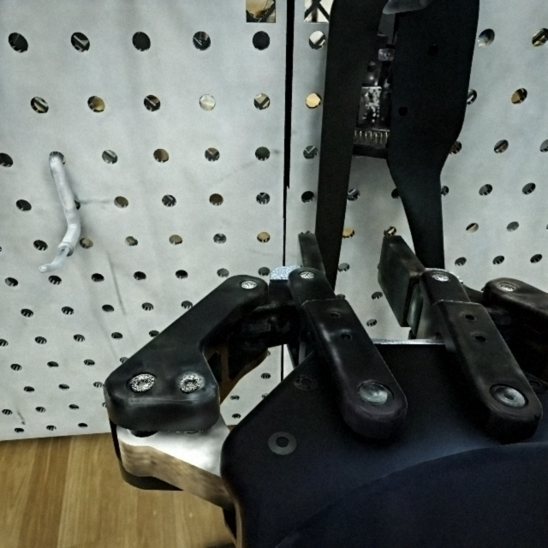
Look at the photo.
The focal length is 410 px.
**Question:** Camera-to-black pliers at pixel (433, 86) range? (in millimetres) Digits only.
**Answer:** 162

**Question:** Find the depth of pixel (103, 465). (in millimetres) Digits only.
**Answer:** 330

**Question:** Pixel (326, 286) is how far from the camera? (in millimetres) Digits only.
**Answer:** 122

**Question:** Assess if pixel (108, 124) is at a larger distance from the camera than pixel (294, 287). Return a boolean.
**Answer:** true

